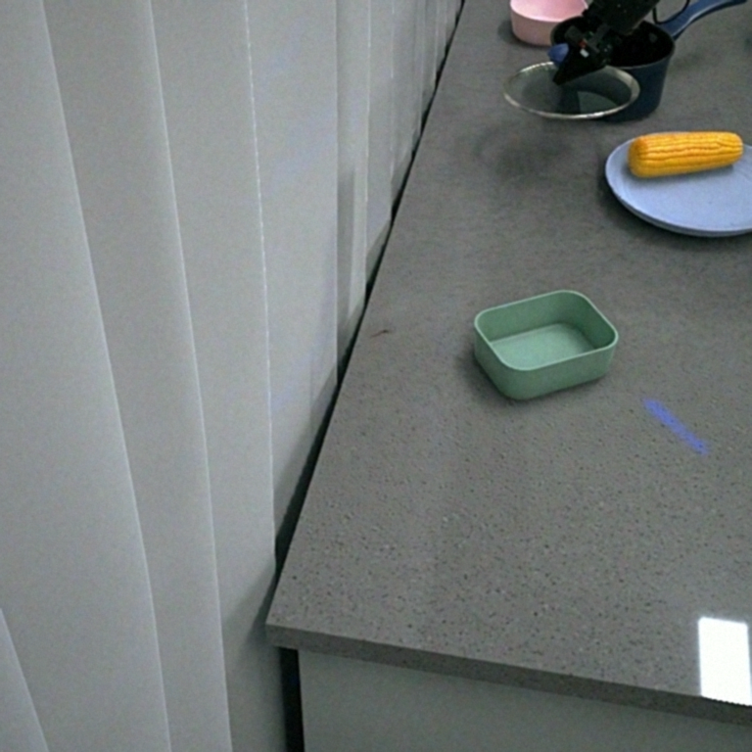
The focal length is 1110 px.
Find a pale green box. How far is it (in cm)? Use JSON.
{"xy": [546, 324], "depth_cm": 118.5}
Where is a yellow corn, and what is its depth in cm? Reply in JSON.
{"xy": [693, 152], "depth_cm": 137.4}
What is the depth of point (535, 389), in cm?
109.7
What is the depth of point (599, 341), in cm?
114.8
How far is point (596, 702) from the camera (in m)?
0.924
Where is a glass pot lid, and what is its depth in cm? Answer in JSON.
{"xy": [539, 90], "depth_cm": 138.0}
